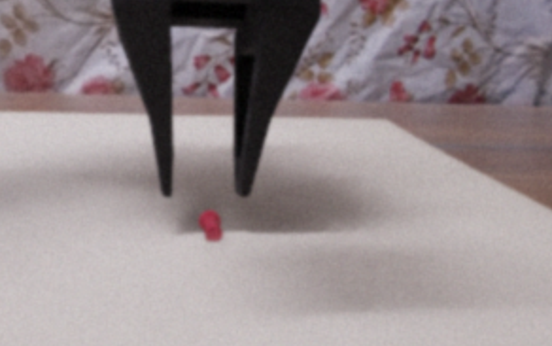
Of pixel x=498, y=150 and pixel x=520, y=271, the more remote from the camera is pixel x=498, y=150.
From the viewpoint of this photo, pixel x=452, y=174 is 330 millimetres away.
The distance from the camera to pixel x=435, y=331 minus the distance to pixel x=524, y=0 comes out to -595 millimetres.
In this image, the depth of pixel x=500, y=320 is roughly 173 millimetres.
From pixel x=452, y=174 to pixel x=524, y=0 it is 542 millimetres.
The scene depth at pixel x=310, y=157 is 344 millimetres.
